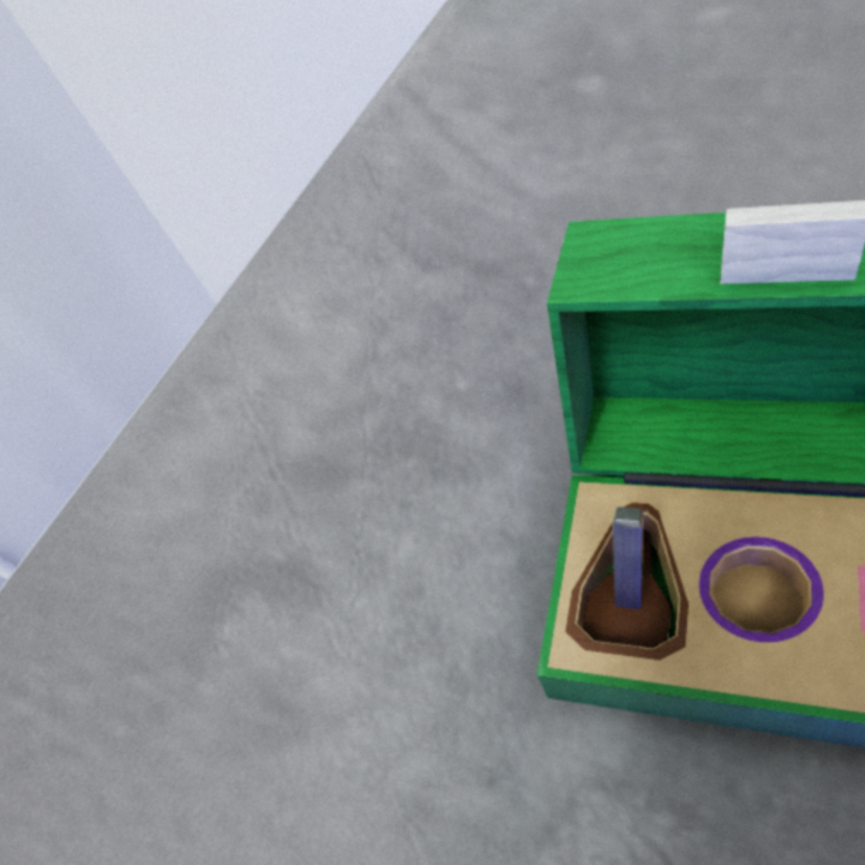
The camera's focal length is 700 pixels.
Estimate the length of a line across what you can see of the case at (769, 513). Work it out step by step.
True span ~ 13.5 cm
Opposite edges: (765, 732), (777, 206)
Span in the image = sqrt((777 - 765)**2 + (732 - 206)**2) = 526 px
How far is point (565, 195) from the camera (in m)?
0.355
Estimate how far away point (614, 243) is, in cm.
19.3
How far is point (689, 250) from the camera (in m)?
0.184
